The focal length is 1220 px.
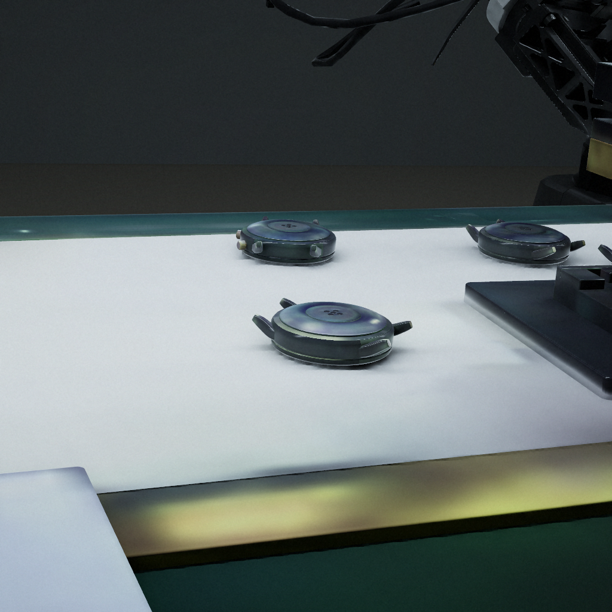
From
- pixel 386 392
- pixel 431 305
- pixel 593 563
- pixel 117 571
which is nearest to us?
pixel 117 571

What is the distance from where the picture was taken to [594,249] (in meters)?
0.699

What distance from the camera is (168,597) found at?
31.8 cm

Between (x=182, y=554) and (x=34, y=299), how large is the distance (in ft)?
0.771

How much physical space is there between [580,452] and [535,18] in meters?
0.250

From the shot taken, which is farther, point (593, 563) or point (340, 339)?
point (340, 339)

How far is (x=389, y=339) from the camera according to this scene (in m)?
0.490

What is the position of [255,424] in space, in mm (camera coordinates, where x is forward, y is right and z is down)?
(420, -17, 41)

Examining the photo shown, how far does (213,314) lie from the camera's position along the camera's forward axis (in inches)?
21.09

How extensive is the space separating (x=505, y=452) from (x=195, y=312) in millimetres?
178

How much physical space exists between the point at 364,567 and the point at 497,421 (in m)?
0.114

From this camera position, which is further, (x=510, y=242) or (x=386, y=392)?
(x=510, y=242)

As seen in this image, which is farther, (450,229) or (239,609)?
(450,229)

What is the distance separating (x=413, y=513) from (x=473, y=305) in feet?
0.725

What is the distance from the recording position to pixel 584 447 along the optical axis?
41.9 cm

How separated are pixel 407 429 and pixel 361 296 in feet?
0.529

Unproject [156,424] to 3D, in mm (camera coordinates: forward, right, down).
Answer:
(414, -51, 40)

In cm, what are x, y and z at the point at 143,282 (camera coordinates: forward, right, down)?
(57.6, -7.7, -1.1)

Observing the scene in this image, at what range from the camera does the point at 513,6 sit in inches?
24.41

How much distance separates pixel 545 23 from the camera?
58.0 centimetres

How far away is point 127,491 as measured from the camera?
36.5 centimetres

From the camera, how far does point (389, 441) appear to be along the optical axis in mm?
413

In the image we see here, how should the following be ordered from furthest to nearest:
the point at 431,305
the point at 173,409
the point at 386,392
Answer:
1. the point at 431,305
2. the point at 386,392
3. the point at 173,409
